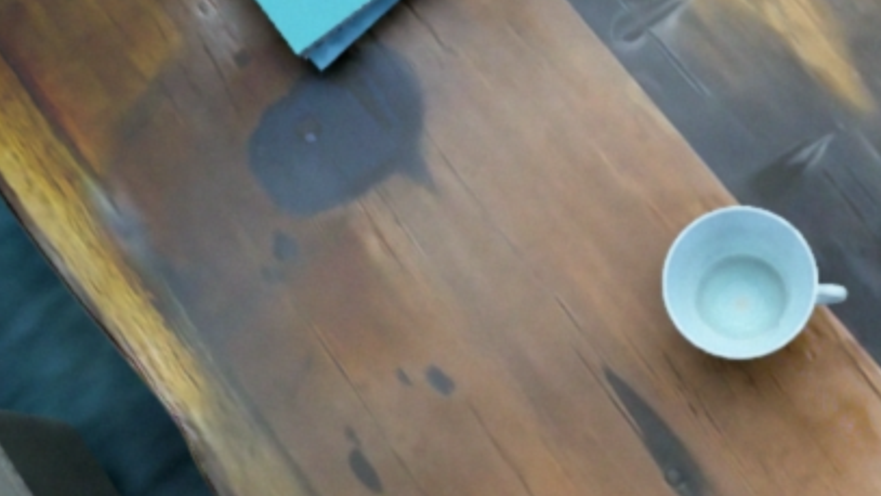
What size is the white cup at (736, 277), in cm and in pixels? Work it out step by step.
Actual span ~ 8.8 cm
Opposite edges: (693, 221), (787, 342)
Span in pixels = sqrt((787 - 693)**2 + (342 - 221)**2) = 153 px
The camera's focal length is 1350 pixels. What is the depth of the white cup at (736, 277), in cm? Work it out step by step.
Distance = focal length * actual span / span in pixels = 1350 * 8.8 / 153 = 77.6 cm
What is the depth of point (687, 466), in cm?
82.0
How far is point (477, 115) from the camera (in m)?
0.877
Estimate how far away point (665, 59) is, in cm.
87.5
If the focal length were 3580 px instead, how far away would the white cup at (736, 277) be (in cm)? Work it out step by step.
Distance = focal length * actual span / span in pixels = 3580 * 8.8 / 153 = 205.9 cm
